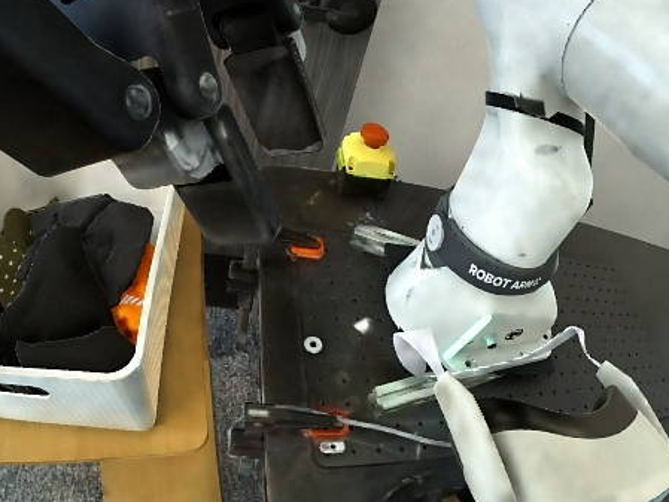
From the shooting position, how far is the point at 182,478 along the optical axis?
92.2 centimetres

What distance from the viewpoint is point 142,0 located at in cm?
6.1

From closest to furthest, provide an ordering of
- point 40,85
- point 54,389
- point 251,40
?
1. point 40,85
2. point 251,40
3. point 54,389

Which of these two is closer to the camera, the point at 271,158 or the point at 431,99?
the point at 271,158

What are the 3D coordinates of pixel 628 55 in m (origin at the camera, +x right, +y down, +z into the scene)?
(0.171, -0.122, 0.193)

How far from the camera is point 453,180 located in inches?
47.71

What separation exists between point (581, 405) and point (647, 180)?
1.195 m

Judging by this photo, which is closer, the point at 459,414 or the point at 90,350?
the point at 459,414

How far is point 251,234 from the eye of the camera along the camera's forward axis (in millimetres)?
104

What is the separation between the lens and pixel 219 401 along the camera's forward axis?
1106 millimetres

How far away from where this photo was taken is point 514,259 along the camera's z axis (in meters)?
0.339

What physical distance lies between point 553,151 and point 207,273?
102.5 centimetres

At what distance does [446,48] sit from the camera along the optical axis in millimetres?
889

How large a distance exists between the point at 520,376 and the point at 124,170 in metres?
0.511

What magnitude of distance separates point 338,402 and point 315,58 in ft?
1.922

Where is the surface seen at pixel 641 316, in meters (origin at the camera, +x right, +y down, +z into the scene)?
(0.574, 0.100, 0.645)

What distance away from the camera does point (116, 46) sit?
6.8 centimetres

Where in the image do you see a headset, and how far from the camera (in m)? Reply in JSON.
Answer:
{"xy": [587, 486], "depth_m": 0.180}
